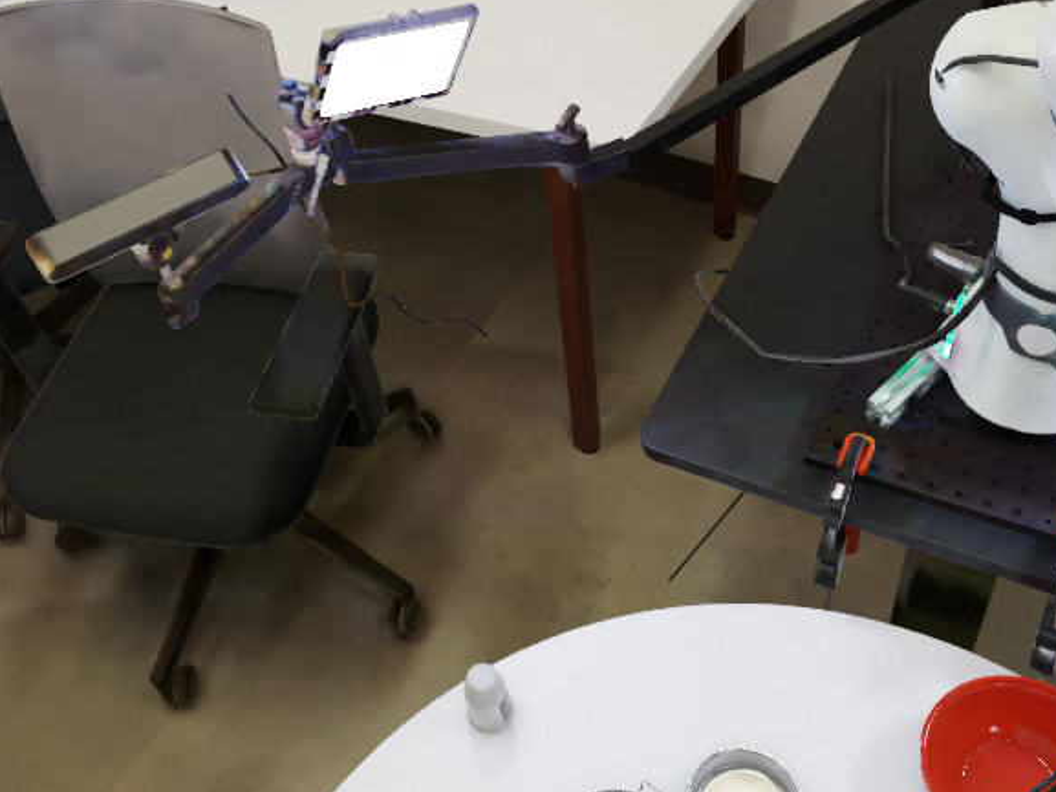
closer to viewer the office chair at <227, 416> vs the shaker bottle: The shaker bottle.
